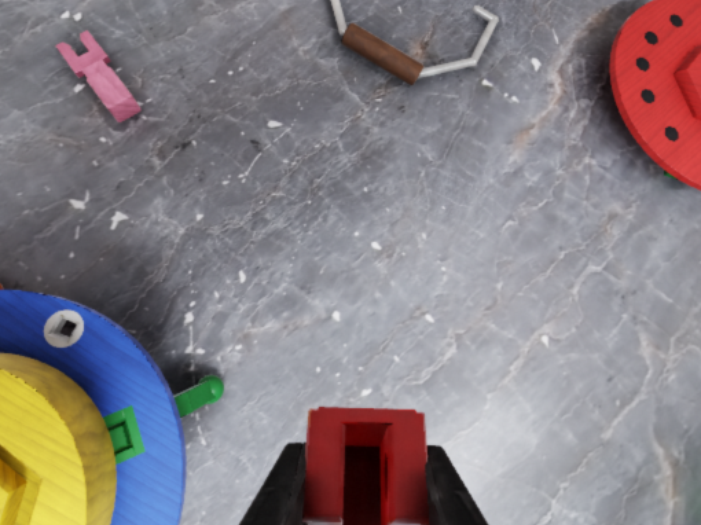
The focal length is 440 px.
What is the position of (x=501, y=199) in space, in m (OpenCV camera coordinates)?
(0.106, -0.045, 0.304)

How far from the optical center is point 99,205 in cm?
26.2

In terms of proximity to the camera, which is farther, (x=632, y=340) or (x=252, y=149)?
(x=632, y=340)

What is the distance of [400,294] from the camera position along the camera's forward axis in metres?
0.284

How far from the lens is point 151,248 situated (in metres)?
0.263

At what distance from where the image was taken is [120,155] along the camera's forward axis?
0.877ft

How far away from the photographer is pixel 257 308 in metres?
0.269

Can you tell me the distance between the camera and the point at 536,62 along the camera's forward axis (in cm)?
32.5

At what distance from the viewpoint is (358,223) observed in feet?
0.936

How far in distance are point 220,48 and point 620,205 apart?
12.14 inches

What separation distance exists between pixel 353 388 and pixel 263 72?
21.4 cm

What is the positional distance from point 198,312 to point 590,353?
0.252m

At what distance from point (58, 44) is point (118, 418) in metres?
0.232

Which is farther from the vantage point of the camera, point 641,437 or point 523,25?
point 523,25

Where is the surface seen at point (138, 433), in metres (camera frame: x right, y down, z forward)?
(-0.091, 0.071, 0.199)

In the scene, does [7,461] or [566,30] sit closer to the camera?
[7,461]

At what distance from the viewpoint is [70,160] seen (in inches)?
10.33
